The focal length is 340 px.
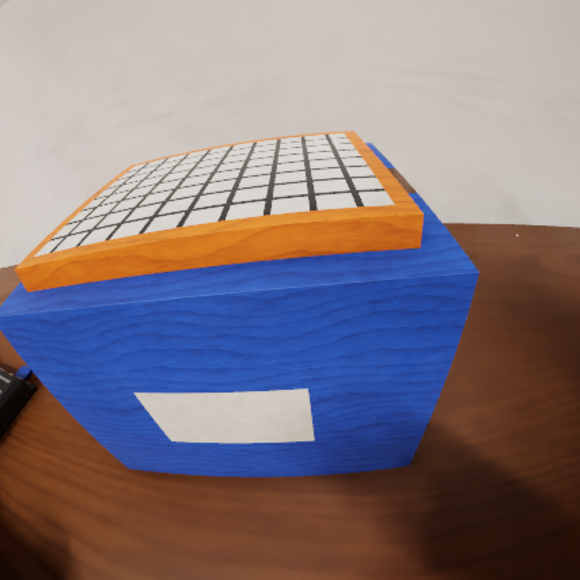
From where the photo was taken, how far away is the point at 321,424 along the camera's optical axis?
0.370 ft

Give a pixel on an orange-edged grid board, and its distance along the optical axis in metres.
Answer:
(219, 218), 0.086 metres

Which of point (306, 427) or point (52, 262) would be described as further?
point (306, 427)

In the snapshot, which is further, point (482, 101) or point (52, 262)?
point (482, 101)

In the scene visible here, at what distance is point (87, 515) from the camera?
12.8 centimetres

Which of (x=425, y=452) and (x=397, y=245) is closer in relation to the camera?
(x=397, y=245)

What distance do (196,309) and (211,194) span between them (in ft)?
0.14

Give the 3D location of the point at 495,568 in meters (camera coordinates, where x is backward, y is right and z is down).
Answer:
(-0.091, 0.091, 0.121)

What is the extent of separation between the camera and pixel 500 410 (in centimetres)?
15.5

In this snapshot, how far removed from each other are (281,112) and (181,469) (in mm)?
285

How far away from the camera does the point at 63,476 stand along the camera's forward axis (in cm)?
14.7

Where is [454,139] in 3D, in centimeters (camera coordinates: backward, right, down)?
(-27.1, 15.6, -14.4)

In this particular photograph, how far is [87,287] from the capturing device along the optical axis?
8.7 centimetres

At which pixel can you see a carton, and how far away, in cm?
[364, 360], 9.1 cm

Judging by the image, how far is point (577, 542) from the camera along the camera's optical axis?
3.30 inches

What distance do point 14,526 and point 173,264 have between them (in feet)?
0.66

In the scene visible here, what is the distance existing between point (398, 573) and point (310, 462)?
67 millimetres

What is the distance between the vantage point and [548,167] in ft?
0.88

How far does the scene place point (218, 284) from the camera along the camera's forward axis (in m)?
0.08
